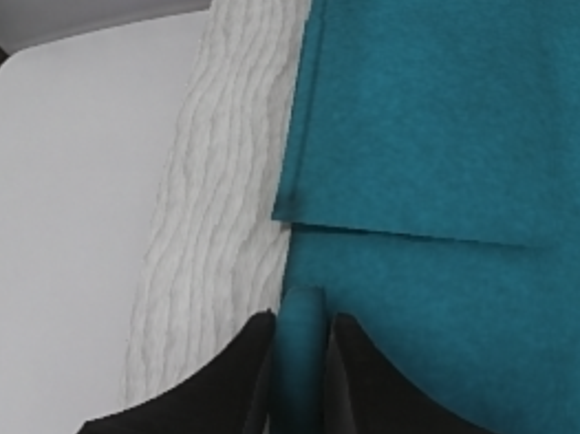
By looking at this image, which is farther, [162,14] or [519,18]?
[162,14]

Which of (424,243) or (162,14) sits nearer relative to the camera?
(424,243)

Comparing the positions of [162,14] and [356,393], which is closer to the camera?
[356,393]

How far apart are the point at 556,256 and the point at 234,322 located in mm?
98

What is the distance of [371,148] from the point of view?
0.139 meters

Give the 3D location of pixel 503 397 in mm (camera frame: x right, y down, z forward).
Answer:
(57, 48, 108)

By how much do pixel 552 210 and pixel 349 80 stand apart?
0.077m

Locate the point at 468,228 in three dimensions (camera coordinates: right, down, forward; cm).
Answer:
(5.1, 0.3, 12.6)

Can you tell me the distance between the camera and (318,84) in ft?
0.493

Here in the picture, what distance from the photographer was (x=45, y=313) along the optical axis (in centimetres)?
26.9

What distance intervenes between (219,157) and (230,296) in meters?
0.049

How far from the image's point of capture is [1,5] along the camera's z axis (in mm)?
320

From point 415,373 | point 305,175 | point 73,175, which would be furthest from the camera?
point 73,175

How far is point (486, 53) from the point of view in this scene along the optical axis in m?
0.144

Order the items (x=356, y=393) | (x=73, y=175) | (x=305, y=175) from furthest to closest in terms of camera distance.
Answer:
(x=73, y=175)
(x=305, y=175)
(x=356, y=393)

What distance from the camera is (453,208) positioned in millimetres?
128

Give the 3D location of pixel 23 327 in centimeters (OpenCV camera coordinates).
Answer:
(-17.7, 7.3, 26.9)

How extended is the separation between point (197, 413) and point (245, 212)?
0.090 m

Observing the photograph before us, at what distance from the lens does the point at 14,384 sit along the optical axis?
25.5 cm

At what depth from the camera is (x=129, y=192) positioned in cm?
28.8

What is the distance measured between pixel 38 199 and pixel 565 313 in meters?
0.323

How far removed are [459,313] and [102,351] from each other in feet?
0.698

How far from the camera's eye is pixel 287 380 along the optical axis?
101mm
